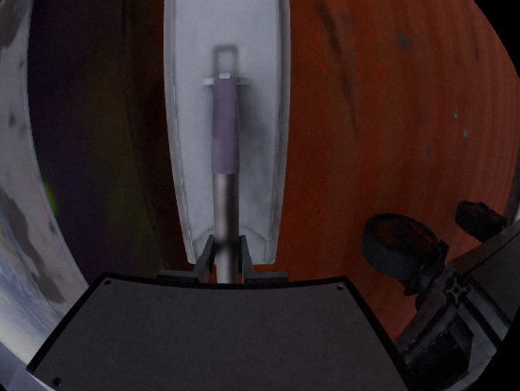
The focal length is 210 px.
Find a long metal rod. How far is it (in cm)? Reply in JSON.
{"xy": [221, 122], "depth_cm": 14.9}
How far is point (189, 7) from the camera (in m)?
0.129
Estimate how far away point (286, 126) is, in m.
0.185
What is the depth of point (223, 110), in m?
0.148
